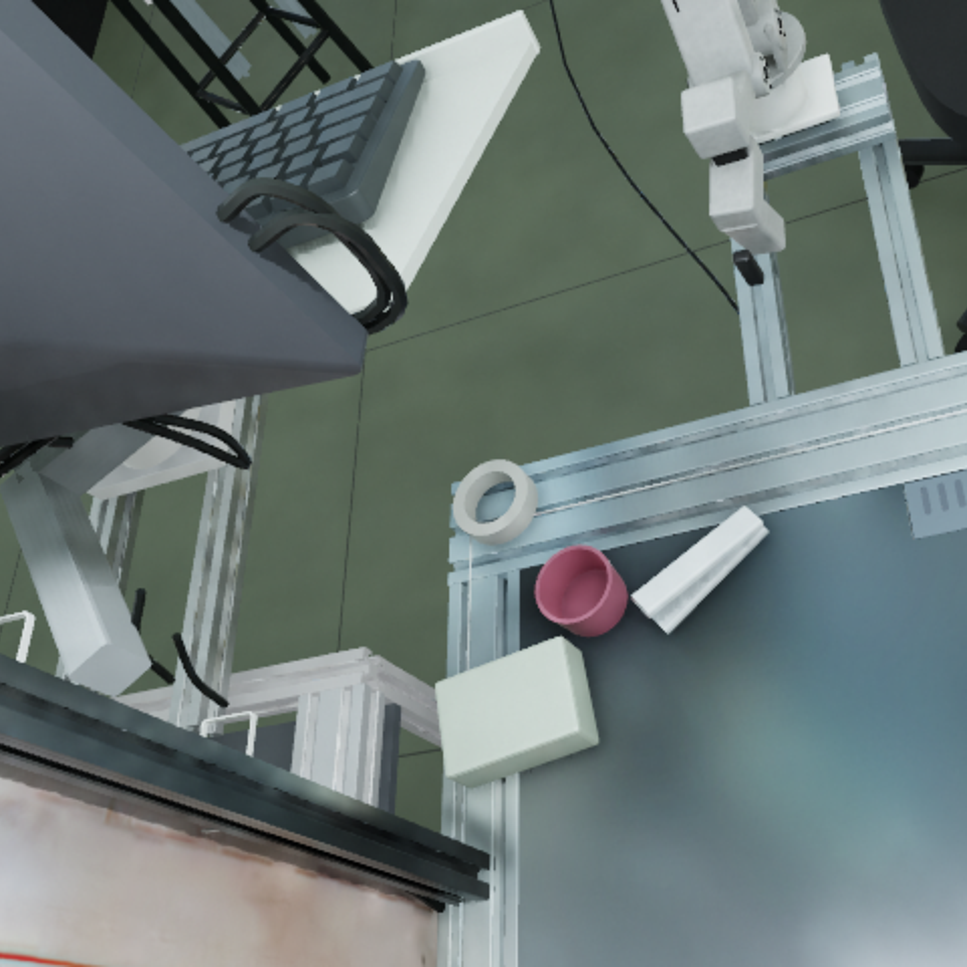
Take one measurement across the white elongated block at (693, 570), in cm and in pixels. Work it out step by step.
Actual size ≈ 10.2 cm
Edges: (648, 616), (753, 511)
Apparent size = √((753 − 648)² + (616 − 511)²) = 148 px
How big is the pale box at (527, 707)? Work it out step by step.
Actual size ≈ 10.4 cm
Edges: (441, 738), (588, 687)
Apparent size = √((588 − 441)² + (738 − 687)²) = 156 px
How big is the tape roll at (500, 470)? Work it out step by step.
Actual size ≈ 6.3 cm
Edges: (465, 532), (524, 473)
Apparent size = √((524 − 465)² + (532 − 473)²) = 83 px
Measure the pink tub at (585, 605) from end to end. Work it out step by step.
Actual size ≈ 6.4 cm
Edges: (549, 560), (614, 625)
Apparent size = √((614 − 549)² + (625 − 560)²) = 92 px
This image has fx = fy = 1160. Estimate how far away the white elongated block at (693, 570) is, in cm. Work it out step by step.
Distance from the camera = focal length × actual size ÷ apparent size = 1160 × 10.2 ÷ 148 = 79.9 cm
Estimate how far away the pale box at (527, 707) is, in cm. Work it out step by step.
Distance from the camera = focal length × actual size ÷ apparent size = 1160 × 10.4 ÷ 156 = 77.3 cm
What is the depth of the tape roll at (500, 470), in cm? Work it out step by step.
Distance from the camera = focal length × actual size ÷ apparent size = 1160 × 6.3 ÷ 83 = 88.0 cm
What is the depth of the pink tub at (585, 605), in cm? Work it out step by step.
Distance from the camera = focal length × actual size ÷ apparent size = 1160 × 6.4 ÷ 92 = 80.7 cm
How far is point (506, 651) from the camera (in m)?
0.83
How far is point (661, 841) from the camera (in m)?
0.72
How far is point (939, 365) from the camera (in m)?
0.80
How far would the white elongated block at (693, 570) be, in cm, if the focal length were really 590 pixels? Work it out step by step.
Distance from the camera = focal length × actual size ÷ apparent size = 590 × 10.2 ÷ 148 = 40.7 cm
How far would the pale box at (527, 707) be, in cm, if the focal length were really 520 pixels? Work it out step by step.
Distance from the camera = focal length × actual size ÷ apparent size = 520 × 10.4 ÷ 156 = 34.7 cm
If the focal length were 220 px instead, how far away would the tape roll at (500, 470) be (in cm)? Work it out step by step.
Distance from the camera = focal length × actual size ÷ apparent size = 220 × 6.3 ÷ 83 = 16.7 cm
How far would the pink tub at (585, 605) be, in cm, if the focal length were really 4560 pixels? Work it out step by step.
Distance from the camera = focal length × actual size ÷ apparent size = 4560 × 6.4 ÷ 92 = 317.2 cm
